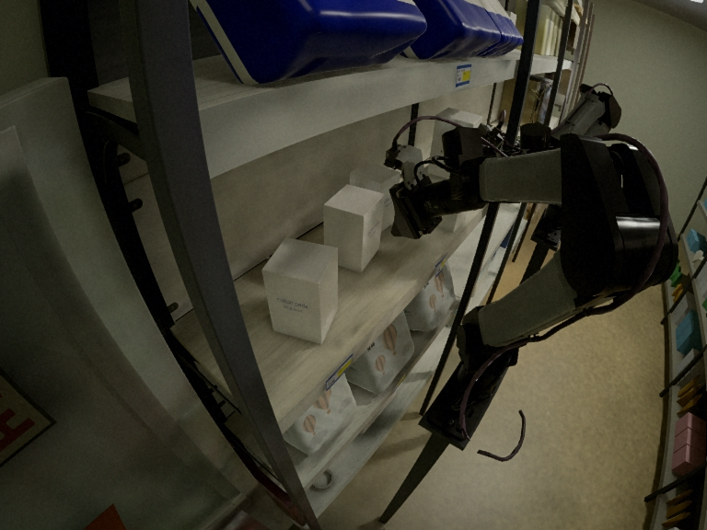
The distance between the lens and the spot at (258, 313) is 0.655 metres.
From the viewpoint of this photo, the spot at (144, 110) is 0.156 metres away.
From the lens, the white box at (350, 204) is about 0.692 metres away.
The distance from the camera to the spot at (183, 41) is 0.146 metres.
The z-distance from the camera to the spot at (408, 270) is 0.767 metres.
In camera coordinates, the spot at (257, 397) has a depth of 0.354 metres.
